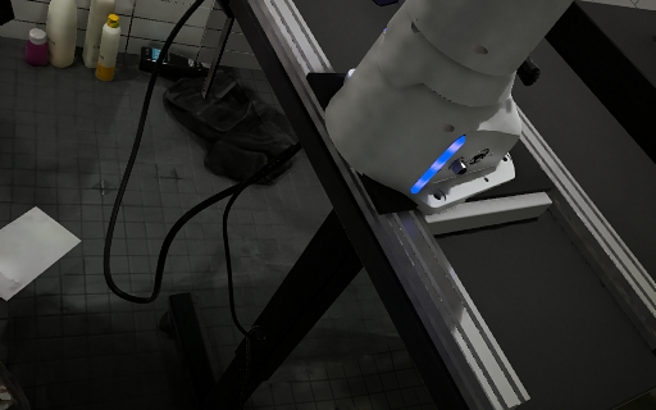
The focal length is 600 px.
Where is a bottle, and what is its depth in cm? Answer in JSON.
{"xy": [64, 33], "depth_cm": 166.5}
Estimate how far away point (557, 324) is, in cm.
58.1
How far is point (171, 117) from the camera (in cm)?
180.3
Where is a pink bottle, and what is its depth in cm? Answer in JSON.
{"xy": [33, 51], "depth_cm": 167.9}
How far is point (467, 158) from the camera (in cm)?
57.2
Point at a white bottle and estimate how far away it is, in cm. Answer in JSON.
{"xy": [108, 68], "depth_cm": 175.7}
